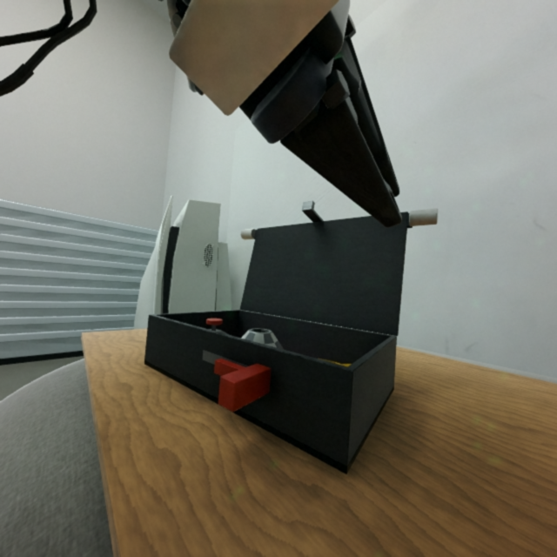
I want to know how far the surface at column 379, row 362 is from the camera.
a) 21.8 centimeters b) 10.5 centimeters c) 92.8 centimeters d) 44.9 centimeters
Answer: b) 10.5 centimeters
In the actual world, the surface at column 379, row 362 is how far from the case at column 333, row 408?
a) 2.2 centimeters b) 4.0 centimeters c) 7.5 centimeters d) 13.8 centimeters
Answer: b) 4.0 centimeters
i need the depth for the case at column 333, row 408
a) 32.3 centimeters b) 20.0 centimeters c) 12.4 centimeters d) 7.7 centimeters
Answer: d) 7.7 centimeters
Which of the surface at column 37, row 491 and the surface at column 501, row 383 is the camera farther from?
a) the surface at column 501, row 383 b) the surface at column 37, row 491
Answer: a) the surface at column 501, row 383
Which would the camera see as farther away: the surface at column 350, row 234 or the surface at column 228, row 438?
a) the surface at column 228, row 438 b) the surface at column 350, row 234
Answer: b) the surface at column 350, row 234
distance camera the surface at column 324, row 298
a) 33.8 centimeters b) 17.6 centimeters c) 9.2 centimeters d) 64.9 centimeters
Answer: b) 17.6 centimeters
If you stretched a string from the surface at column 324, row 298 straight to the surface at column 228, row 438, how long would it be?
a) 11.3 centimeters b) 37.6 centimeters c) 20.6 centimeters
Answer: a) 11.3 centimeters
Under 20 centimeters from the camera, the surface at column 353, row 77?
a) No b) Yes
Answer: b) Yes
